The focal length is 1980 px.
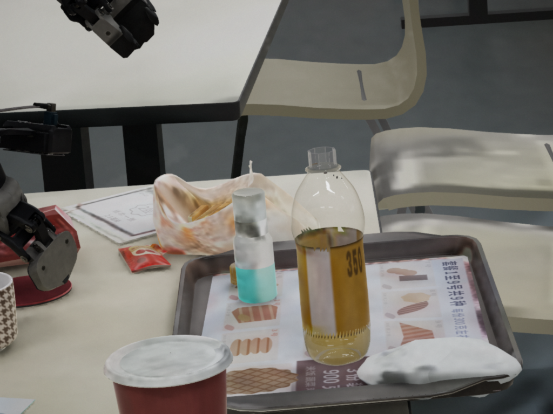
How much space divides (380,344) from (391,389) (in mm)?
142

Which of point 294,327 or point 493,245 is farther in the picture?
point 493,245

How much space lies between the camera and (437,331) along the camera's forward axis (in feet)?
5.706

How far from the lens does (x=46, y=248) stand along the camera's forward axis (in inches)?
74.46

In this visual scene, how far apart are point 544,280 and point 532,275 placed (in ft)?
0.087

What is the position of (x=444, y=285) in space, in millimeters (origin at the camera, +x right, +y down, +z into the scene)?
(158, 74, 1860)

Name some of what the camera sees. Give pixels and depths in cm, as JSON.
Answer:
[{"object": "small red packet", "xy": [140, 256], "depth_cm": 201.1}, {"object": "clear tea bottle", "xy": [317, 235], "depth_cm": 163.3}, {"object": "white napkin", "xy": [481, 356], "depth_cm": 158.7}, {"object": "dark tray", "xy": [376, 248], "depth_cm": 195.5}, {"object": "small bottle", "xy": [257, 273], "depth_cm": 184.2}]

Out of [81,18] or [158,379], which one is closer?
[158,379]

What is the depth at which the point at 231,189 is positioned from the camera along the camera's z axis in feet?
6.903

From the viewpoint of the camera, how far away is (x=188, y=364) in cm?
137.4

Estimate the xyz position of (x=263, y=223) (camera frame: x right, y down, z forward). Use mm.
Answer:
(-12, 16, 1838)

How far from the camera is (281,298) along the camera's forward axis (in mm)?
1858

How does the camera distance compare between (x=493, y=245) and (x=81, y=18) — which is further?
(x=493, y=245)

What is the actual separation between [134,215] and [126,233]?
0.066 meters

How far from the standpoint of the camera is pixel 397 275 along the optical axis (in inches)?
74.80

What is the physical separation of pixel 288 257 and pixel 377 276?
103mm

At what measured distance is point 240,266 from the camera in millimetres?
1846

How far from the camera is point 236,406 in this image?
1568 millimetres
